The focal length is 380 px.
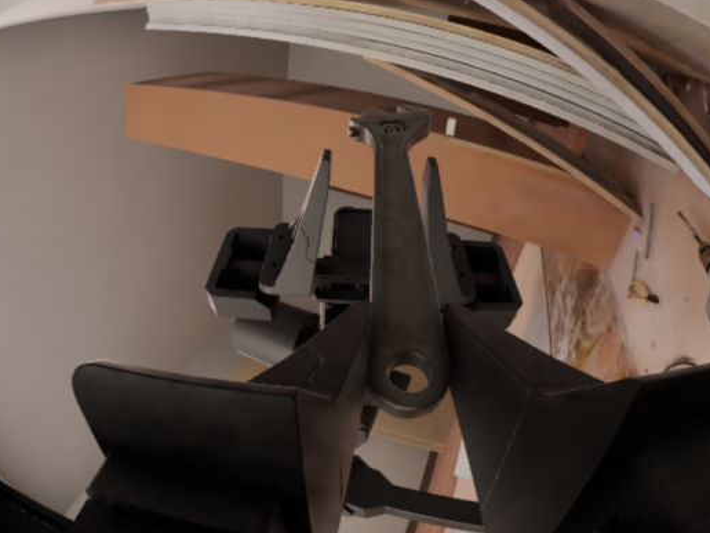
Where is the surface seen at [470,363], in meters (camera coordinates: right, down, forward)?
(0.026, 0.022, 0.080)

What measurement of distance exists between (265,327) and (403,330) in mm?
210

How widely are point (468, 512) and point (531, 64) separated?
888 mm

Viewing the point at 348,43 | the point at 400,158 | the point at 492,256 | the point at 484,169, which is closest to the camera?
the point at 400,158

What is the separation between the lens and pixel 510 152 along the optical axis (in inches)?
39.17

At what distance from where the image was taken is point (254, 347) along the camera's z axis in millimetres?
293

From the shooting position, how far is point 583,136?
1.557m

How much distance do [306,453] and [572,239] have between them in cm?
120.0

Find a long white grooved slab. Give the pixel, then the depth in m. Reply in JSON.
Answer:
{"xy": [639, 149], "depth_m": 0.693}

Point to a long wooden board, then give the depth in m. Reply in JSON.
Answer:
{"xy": [468, 104], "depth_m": 0.899}

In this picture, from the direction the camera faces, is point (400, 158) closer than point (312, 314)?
Yes

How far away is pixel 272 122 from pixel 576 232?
104.4cm

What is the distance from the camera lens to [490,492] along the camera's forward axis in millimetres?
65

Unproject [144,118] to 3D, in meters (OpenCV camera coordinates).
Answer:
(-0.906, -0.620, 1.342)

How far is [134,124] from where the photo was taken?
54.22 inches

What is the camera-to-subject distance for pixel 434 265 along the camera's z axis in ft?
0.627

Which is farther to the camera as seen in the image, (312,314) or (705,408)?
(312,314)

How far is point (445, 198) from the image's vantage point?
1.106 meters

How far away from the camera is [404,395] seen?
85 mm

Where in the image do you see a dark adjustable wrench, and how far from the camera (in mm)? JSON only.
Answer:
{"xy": [399, 318], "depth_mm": 104}
